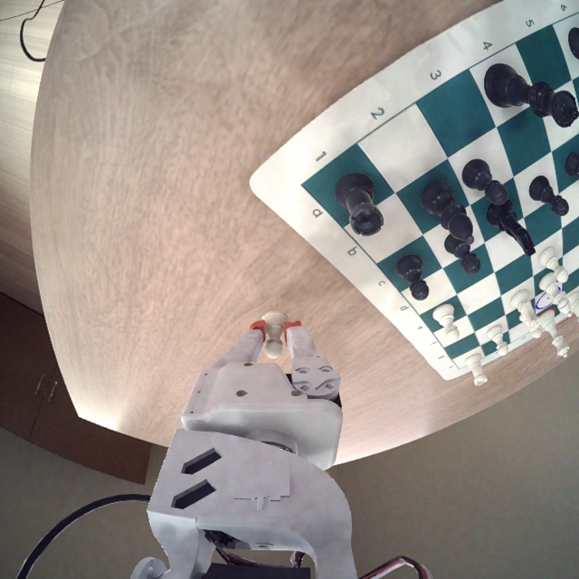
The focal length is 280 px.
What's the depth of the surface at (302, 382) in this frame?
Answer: ~0.110 m
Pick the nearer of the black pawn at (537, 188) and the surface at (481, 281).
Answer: the black pawn at (537, 188)
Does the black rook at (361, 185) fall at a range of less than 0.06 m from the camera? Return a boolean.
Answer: false
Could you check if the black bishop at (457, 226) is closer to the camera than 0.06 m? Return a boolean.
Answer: false
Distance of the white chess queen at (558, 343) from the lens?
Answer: ~0.205 m
